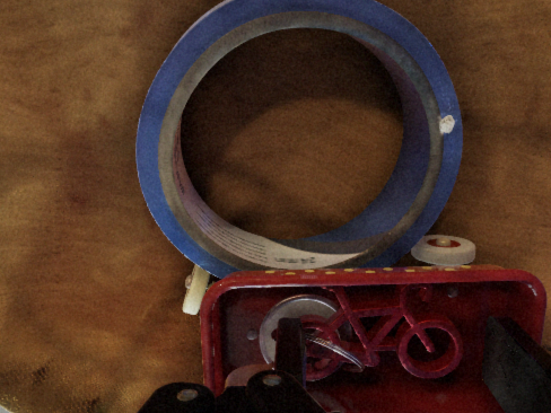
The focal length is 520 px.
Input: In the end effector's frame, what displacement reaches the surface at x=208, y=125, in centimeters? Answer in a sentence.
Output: Using the gripper's own axes, the move from the fingertips to the surface at x=208, y=125 is 5.9 centimeters to the left, 6.6 centimeters up and 2.3 centimeters forward.
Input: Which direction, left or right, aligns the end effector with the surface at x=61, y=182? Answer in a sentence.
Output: From the hand's current position, the surface at x=61, y=182 is to the left.
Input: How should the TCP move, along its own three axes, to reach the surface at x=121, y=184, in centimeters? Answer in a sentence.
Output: The end effector reaches the surface at x=121, y=184 with its fingertips after moving 8.7 centimeters to the left, 4.7 centimeters up and 1.5 centimeters forward.
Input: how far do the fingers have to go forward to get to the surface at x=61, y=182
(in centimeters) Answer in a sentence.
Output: Depth-wise, along the approach, the surface at x=61, y=182 lies in front of the fingers by 0.5 centimeters.
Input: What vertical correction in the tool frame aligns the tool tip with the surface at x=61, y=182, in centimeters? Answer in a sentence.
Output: According to the wrist camera, the surface at x=61, y=182 sits relative to the claw's center line at 4.9 centimeters up.
